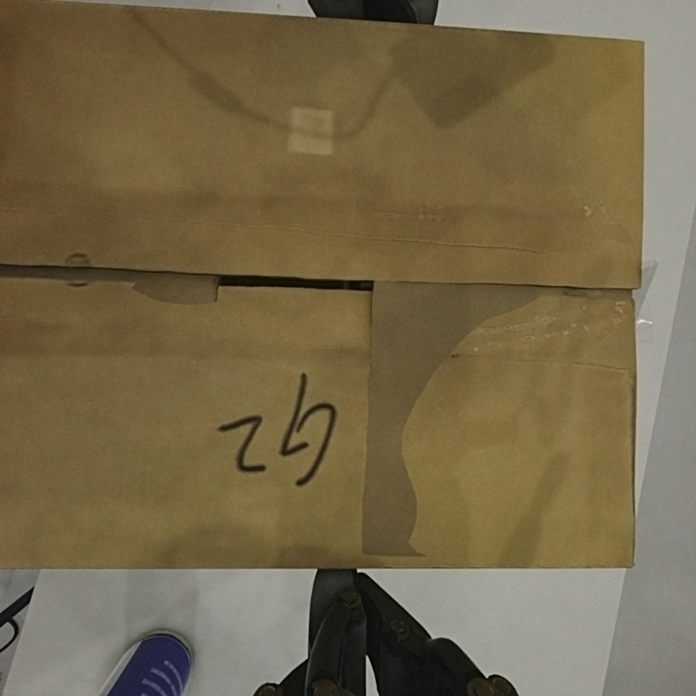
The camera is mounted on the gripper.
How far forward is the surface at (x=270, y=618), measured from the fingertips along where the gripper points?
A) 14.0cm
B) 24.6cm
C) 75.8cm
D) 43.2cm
A) 14.0cm
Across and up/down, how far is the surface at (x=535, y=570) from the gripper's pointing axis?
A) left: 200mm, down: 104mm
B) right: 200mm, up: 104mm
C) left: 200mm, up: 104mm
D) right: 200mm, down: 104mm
D) right: 200mm, down: 104mm
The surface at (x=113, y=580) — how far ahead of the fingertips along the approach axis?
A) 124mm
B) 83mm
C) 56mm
A) 124mm
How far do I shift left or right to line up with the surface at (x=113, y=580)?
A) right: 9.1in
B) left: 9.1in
B) left: 9.1in
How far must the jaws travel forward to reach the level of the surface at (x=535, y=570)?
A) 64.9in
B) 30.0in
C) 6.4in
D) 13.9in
C) 6.4in
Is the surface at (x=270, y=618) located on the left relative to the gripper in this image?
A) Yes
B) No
A) Yes
